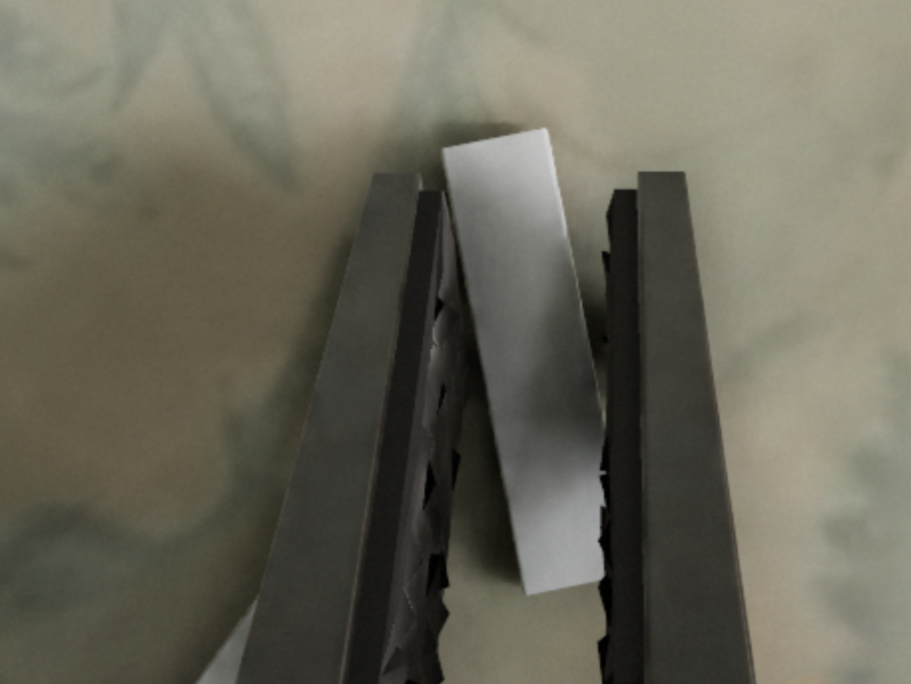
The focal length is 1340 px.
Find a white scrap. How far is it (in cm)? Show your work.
Location: (561, 527)
Endpoints: (494, 137), (578, 584)
Apparent span = √((578 − 494)² + (584 − 137)²) = 455 px
Real span ≈ 4.2 cm
Depth = focal length × real span / apparent span = 1340 × 4.2 / 455 = 12.4 cm
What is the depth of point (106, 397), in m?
0.13
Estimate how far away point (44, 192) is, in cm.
13.3
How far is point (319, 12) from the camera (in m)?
0.14
